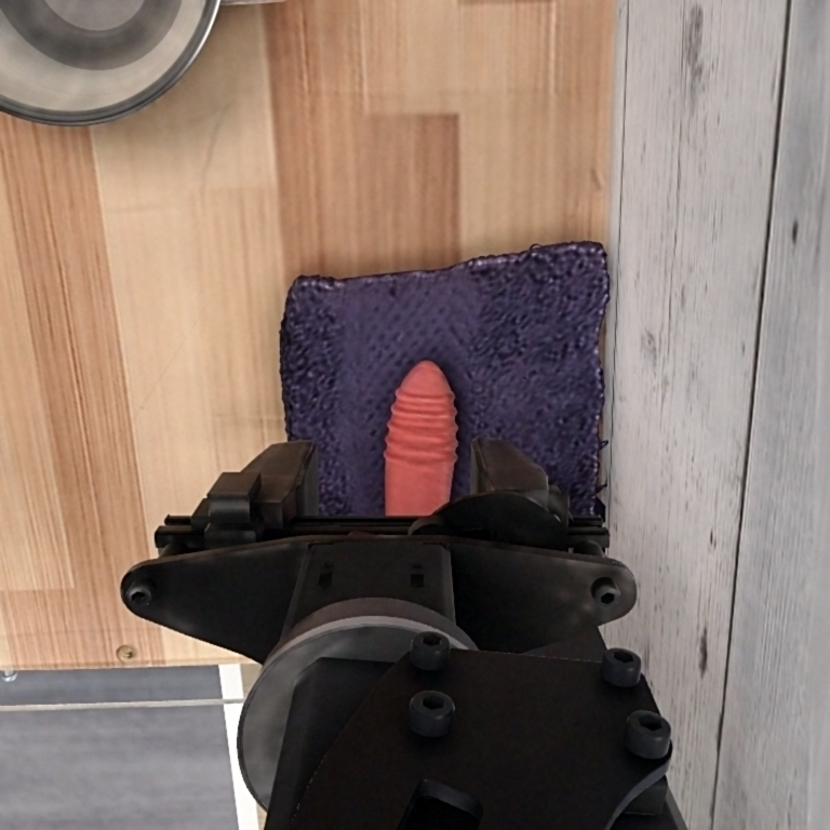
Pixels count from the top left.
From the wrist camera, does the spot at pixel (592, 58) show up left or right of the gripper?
That's right.
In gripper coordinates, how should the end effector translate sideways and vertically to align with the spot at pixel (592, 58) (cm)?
You'd move 6.4 centimeters right and 11.6 centimeters up.
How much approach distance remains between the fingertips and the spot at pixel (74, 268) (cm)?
6.5 centimeters along the approach axis.
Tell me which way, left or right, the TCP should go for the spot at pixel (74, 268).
I'm going with left.
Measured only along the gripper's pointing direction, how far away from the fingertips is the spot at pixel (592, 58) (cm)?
Roughly 6.4 centimeters.
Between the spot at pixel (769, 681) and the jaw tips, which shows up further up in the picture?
In the picture, the jaw tips appear further up.
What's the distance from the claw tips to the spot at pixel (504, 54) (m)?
About 0.139 meters.
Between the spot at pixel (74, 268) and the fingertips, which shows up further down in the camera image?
The fingertips are further down in the camera image.
